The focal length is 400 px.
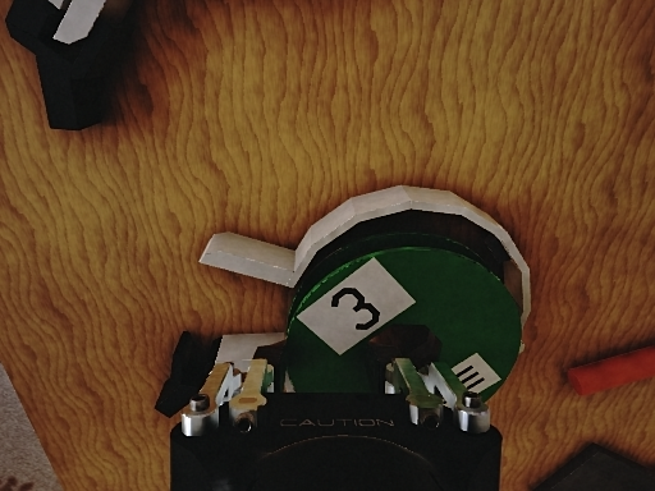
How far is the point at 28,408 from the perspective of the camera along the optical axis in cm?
27.3

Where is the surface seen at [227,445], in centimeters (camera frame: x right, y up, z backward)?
(-2.6, -5.2, -10.5)

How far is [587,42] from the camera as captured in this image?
0.187 m

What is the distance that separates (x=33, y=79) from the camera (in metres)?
0.184

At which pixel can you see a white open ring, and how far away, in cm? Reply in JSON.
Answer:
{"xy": [394, 200], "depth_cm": 19.8}

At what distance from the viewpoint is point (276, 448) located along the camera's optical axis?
0.341ft

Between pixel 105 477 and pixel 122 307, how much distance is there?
162 mm

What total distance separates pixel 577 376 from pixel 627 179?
5.18 inches

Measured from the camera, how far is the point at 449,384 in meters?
0.131

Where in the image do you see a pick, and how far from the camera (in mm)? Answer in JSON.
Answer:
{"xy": [610, 371], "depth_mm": 263}

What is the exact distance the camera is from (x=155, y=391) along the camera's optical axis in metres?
0.271

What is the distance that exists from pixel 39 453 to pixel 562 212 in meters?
1.604

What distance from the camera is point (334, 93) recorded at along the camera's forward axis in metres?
0.192

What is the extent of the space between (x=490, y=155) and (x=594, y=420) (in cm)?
23.2

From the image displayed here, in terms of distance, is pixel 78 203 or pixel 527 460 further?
pixel 527 460

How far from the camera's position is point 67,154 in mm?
199

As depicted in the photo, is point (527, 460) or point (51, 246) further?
point (527, 460)

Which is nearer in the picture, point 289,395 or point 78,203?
point 289,395

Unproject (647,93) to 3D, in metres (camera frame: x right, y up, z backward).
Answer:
(0.158, 0.075, -0.199)
